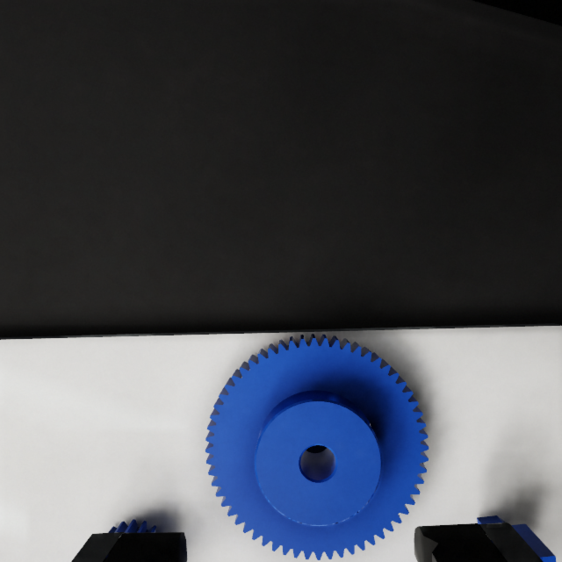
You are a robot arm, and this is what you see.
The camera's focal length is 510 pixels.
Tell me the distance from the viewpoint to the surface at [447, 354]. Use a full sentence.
Looking through the camera, the surface at [447, 354] is about 15 cm away.
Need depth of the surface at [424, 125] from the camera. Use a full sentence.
Measured from the camera, the surface at [424, 125] is 16 cm away.
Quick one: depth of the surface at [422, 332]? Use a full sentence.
The estimated depth of the surface at [422, 332] from the camera is 15 cm.
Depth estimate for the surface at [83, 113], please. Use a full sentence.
The distance from the camera to the surface at [83, 113] comes out to 16 cm.
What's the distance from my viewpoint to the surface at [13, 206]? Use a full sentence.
Looking through the camera, the surface at [13, 206] is about 16 cm away.
